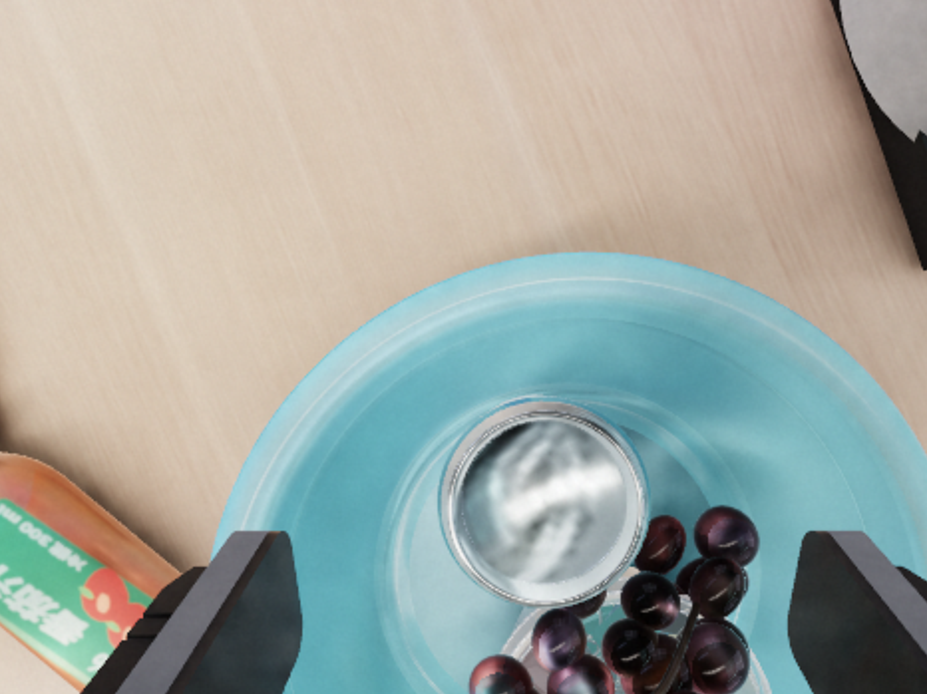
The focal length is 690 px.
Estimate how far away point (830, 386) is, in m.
0.198
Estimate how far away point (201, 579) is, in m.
0.087
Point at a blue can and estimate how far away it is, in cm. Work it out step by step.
Pixel: (504, 498)
Opposite edges: (544, 395), (544, 608)
Span in the image = 608 − 395 = 213 px
Real span ≈ 5.0 cm
Distance from the camera = focal length × real span ÷ span in the image = 690 × 5.0 ÷ 213 = 16.2 cm
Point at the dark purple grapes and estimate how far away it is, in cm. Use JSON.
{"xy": [671, 691], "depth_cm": 19.6}
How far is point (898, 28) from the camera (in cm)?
23.3
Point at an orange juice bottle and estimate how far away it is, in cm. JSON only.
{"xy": [66, 555], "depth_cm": 24.3}
